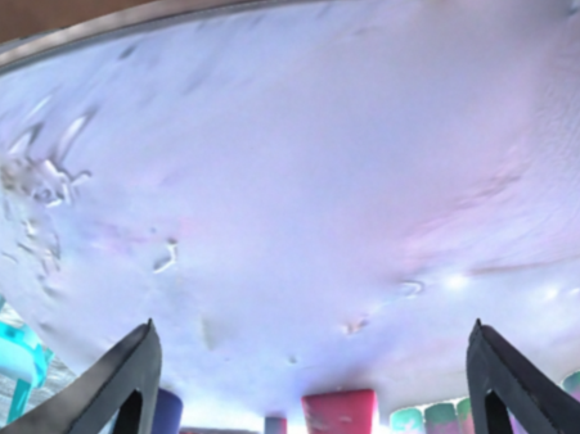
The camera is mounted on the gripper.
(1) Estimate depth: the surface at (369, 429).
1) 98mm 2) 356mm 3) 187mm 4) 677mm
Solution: 2) 356mm
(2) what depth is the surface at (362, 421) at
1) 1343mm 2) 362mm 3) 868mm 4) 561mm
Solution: 2) 362mm
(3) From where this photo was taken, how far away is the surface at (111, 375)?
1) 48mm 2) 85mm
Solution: 2) 85mm
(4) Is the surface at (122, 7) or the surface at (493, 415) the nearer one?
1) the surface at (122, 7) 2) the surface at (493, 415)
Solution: 2) the surface at (493, 415)
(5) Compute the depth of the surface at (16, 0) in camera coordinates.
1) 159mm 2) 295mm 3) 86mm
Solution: 2) 295mm
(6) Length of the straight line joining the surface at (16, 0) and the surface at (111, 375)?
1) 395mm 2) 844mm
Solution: 1) 395mm
